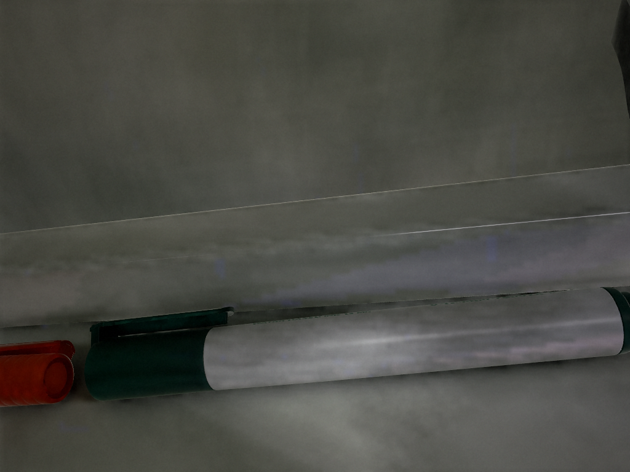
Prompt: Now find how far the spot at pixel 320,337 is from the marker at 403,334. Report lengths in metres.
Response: 0.021

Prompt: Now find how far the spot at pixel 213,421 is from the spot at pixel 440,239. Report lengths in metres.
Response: 0.079

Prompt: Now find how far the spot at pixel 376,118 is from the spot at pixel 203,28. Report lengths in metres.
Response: 0.167

